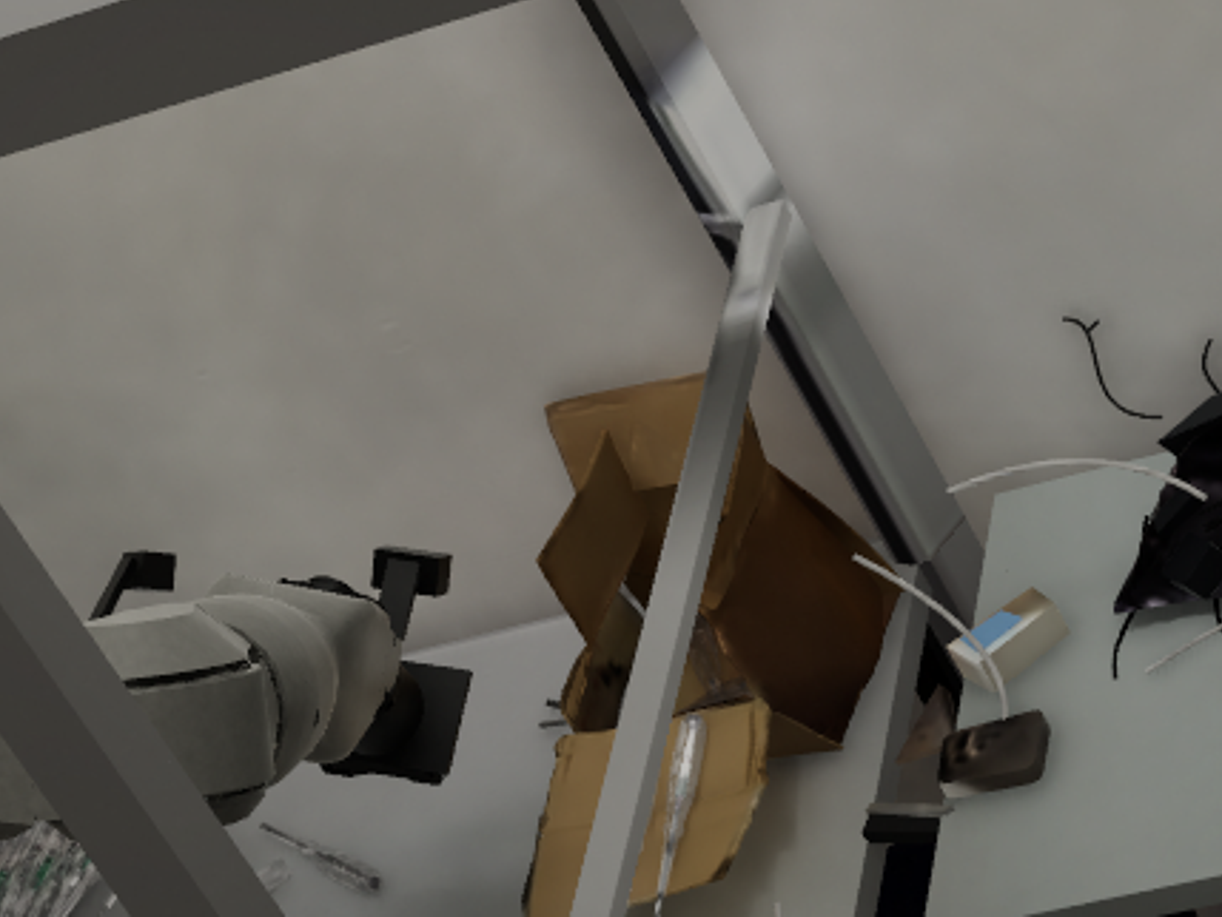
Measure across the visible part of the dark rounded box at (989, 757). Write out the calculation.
Real size: about 6.9 cm
Edges: (937, 771), (1047, 742)
Size in the image = sqrt((1047 - 937)^2 + (771 - 742)^2) = 114 px
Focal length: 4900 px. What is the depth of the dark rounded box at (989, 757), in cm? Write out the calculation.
Depth = focal length * real size / size in the image = 4900 * 6.9 / 114 = 296.6 cm
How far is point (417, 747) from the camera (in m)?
2.91
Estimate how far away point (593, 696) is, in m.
3.14
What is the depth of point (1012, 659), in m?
3.00
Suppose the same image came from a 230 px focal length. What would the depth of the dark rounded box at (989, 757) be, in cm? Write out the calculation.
Depth = focal length * real size / size in the image = 230 * 6.9 / 114 = 13.9 cm
